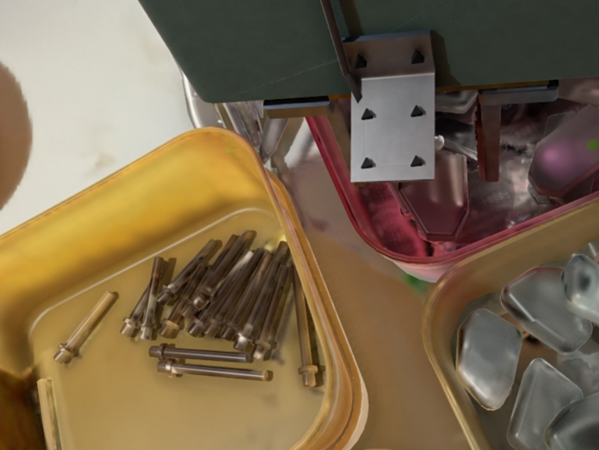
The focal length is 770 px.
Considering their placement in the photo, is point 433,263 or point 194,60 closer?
point 194,60

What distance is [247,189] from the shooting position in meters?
0.402

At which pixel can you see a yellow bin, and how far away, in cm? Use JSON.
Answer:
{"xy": [483, 279], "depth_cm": 36.5}

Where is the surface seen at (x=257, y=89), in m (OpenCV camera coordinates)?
(-0.015, -0.048, 0.274)

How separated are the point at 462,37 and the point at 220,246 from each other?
20.8cm

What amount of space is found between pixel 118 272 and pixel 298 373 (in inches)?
5.07

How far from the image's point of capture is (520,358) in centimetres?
36.3

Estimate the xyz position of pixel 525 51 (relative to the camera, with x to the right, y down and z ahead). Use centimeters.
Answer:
(6.9, -5.3, 24.3)

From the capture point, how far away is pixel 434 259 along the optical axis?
34.0 centimetres

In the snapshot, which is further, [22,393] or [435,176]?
[22,393]

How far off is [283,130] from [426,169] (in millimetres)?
214

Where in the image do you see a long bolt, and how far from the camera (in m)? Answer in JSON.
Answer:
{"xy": [167, 322], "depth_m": 0.398}

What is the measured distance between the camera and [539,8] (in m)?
0.226

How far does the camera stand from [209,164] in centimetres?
38.2

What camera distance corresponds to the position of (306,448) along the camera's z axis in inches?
11.81

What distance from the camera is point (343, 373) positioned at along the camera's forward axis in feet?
1.118

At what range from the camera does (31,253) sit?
39.6 cm

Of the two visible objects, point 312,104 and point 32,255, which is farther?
point 32,255

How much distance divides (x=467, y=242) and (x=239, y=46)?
179 millimetres
